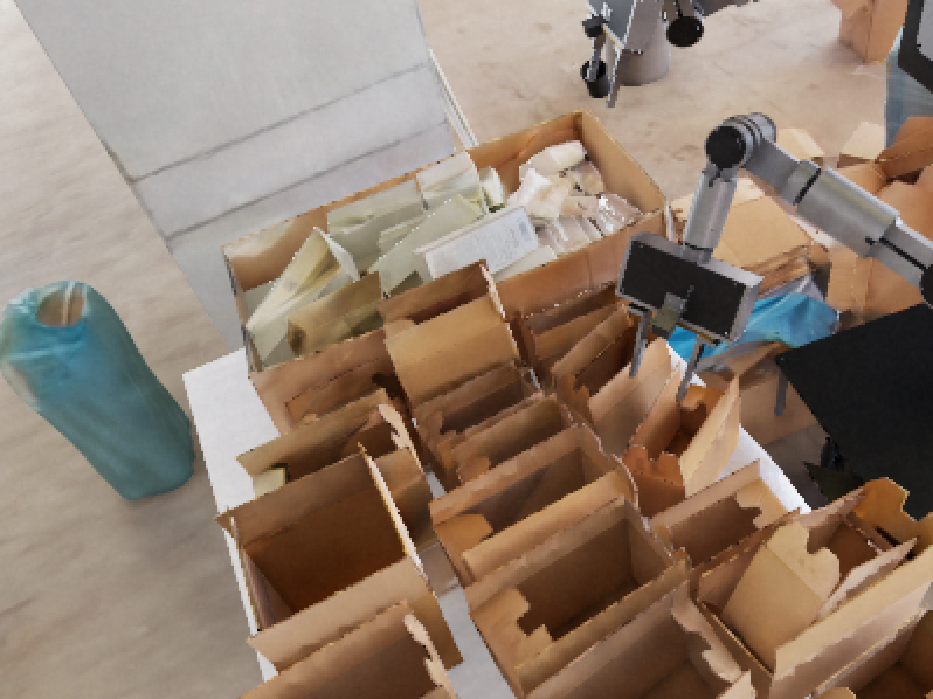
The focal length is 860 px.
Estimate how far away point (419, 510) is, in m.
1.215
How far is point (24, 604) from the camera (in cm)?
207.0
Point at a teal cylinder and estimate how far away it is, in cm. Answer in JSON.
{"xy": [68, 349], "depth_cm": 184.2}
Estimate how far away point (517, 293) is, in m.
1.342
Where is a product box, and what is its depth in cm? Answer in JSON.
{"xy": [330, 319], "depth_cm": 128.0}
